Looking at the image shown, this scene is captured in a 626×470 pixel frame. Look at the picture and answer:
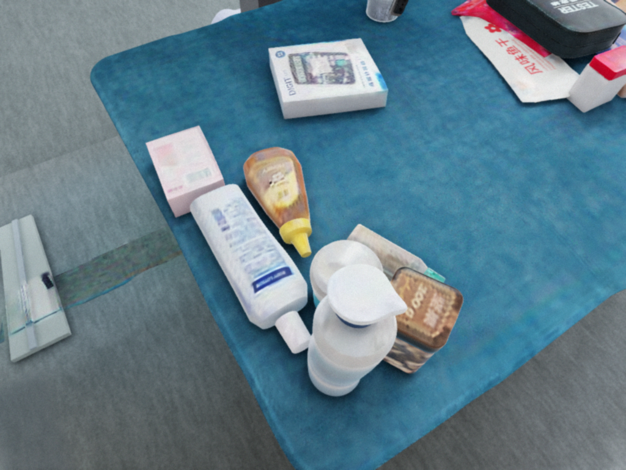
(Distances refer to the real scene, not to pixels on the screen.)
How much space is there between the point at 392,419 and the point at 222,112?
462 mm

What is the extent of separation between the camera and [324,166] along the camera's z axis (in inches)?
22.65

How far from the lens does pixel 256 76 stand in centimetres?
66.7

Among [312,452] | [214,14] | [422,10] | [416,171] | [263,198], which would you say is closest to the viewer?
[312,452]

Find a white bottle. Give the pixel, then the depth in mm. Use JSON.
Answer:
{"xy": [247, 267], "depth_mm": 446}

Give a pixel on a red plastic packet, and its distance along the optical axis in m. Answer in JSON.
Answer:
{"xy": [467, 8], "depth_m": 0.768}

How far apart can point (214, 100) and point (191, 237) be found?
23.7cm

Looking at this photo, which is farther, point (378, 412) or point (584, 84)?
point (584, 84)

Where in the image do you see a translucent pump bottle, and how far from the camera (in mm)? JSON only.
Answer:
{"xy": [337, 359], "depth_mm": 293}

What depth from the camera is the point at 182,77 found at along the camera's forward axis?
660 mm

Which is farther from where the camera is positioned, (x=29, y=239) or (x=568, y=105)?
(x=29, y=239)

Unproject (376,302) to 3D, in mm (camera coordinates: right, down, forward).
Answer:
(40, 42, 266)

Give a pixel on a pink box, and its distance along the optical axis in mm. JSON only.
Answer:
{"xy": [181, 174], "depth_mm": 512}

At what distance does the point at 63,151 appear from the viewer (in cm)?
155.7

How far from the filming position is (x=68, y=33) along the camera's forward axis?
1.918 metres

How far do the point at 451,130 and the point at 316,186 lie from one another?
0.222 m

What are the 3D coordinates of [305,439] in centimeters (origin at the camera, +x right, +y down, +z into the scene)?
(-0.7, 19.2, 40.1)

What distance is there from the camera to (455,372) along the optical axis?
43.8 centimetres

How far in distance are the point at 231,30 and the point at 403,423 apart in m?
0.656

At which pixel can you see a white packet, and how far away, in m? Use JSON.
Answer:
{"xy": [522, 63], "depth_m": 0.687}

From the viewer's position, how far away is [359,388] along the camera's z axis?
426mm

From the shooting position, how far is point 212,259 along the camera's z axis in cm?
49.6
